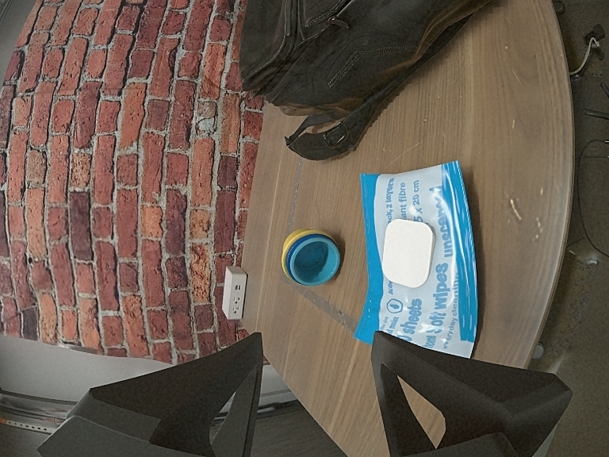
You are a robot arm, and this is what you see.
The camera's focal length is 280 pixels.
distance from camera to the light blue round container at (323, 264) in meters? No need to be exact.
around 0.43 metres
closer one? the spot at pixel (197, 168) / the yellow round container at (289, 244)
the yellow round container at (289, 244)
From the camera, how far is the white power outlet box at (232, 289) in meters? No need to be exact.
around 0.73 metres
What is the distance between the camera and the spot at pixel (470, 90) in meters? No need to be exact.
around 0.24 metres
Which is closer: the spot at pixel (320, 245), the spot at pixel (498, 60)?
the spot at pixel (498, 60)
